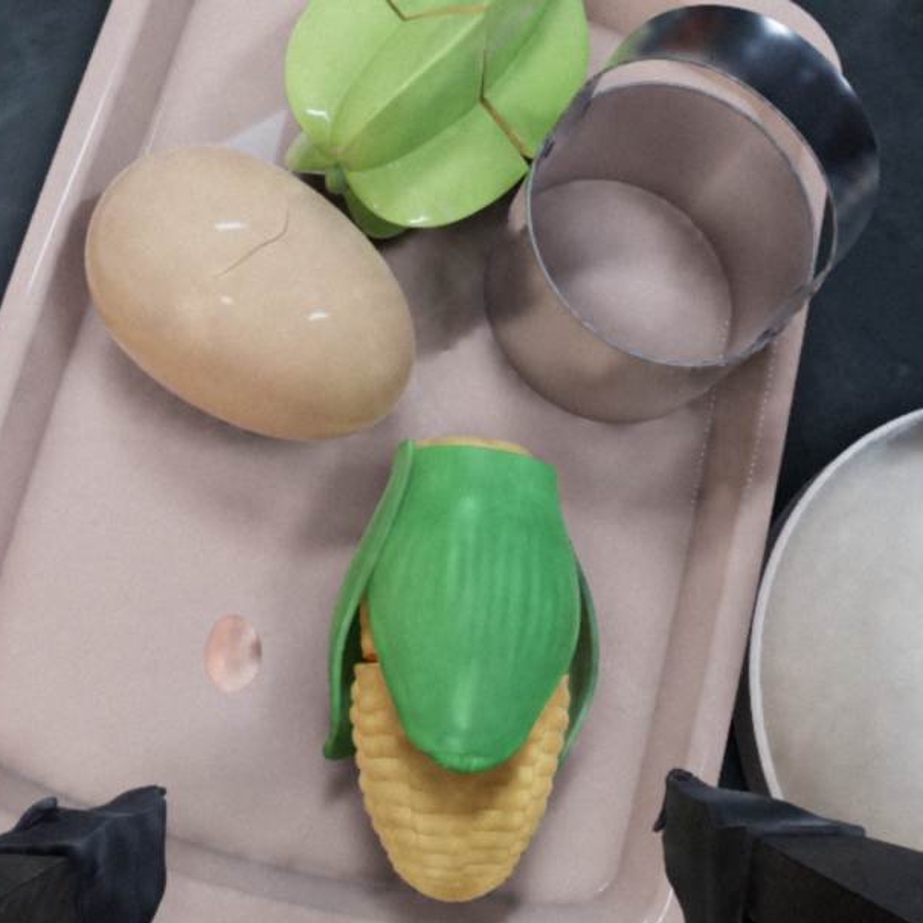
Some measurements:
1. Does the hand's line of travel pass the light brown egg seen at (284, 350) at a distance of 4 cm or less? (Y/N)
N
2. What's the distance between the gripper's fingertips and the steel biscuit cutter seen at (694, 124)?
Around 14.4 cm
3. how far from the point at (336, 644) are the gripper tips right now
Around 4.2 cm
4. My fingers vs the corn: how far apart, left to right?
Right: 1.1 cm
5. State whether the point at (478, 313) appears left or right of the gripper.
Right
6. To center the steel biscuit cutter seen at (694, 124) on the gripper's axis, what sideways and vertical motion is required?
Right: 5.4 cm and up: 8.5 cm
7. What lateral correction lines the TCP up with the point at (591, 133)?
Right: 3.4 cm
